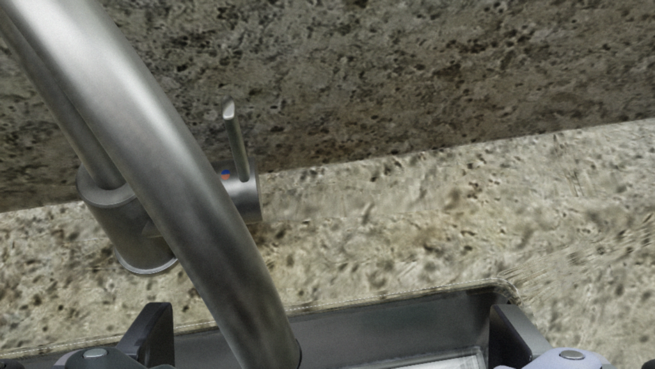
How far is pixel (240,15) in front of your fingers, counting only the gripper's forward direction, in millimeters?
236 millimeters.
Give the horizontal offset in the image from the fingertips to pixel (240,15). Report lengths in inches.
Left by 2.1 inches.
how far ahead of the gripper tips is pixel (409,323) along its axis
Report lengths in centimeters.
35.8 centimeters.
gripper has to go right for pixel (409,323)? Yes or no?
Yes.
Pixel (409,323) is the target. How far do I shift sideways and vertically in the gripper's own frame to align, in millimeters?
Right by 66 millimeters, down by 127 millimeters.
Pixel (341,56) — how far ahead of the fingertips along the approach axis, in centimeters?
27.9 centimeters.
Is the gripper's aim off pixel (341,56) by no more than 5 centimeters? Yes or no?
No.
